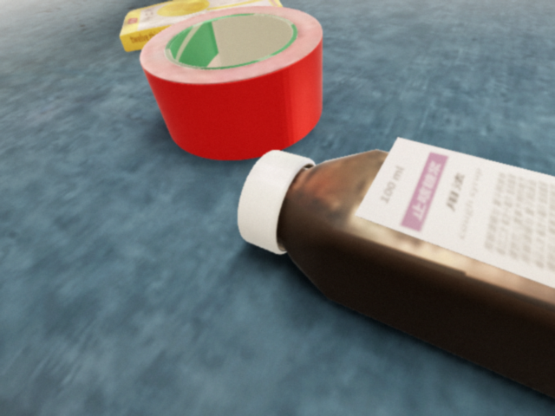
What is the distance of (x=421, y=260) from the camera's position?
8.2 centimetres

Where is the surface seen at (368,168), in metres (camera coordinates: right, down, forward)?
(0.029, -0.013, 0.104)

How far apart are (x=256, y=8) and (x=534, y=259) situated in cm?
20.8

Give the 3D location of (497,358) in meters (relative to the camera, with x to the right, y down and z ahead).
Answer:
(0.062, 0.042, 0.091)

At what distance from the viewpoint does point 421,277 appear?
0.082 m

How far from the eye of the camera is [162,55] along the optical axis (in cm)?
17.4

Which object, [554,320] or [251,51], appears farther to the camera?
[251,51]

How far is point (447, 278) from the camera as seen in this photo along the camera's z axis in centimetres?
7.9

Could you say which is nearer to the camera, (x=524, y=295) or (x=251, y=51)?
(x=524, y=295)

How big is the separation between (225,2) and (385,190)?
318mm

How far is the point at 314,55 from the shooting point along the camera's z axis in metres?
0.164

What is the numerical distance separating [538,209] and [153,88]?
173mm

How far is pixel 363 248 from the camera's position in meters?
0.087

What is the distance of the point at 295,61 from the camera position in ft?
0.506

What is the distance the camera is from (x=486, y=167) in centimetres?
9.9

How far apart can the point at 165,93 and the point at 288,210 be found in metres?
0.100

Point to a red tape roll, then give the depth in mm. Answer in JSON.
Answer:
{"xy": [213, 90], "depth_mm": 150}

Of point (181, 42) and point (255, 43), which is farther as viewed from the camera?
point (255, 43)
